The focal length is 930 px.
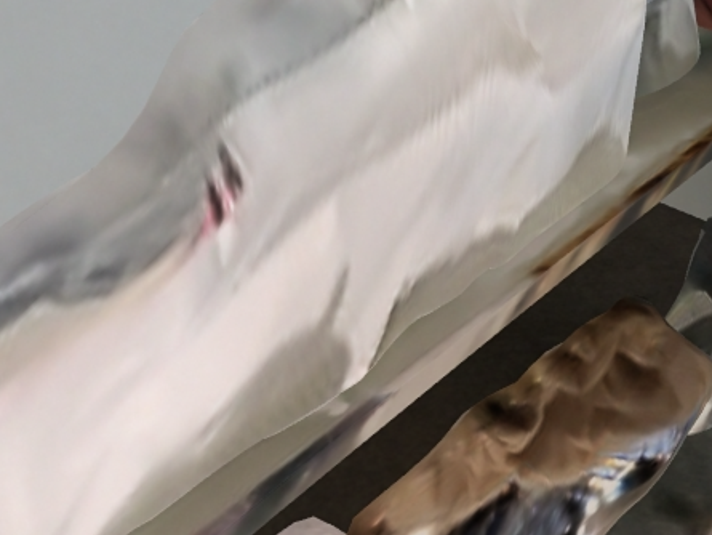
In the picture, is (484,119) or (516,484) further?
(516,484)

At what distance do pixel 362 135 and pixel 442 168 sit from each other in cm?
4.8

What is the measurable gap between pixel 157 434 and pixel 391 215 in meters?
0.148

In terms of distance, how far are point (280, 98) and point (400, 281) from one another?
107 millimetres

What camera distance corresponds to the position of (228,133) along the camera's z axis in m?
0.405

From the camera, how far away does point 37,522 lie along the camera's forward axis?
378 millimetres

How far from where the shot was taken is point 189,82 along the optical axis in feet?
1.333

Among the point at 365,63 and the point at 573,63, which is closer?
the point at 365,63

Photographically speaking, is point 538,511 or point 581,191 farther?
point 538,511

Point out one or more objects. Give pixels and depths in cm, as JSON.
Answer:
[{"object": "brown cloth", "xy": [568, 414], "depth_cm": 64.0}, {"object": "white bag", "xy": [189, 325], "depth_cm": 40.9}]

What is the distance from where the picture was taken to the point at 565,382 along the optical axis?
646 millimetres

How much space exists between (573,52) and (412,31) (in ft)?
0.422

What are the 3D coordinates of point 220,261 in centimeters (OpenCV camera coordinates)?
(-6.0, -0.2, 41.0)

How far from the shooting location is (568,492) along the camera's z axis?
2.053 feet

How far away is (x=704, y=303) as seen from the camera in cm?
80.4

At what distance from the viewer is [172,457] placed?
41.1cm

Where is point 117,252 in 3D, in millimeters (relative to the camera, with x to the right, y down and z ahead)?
(-102, -7, 400)

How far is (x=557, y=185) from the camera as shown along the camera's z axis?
0.528 meters
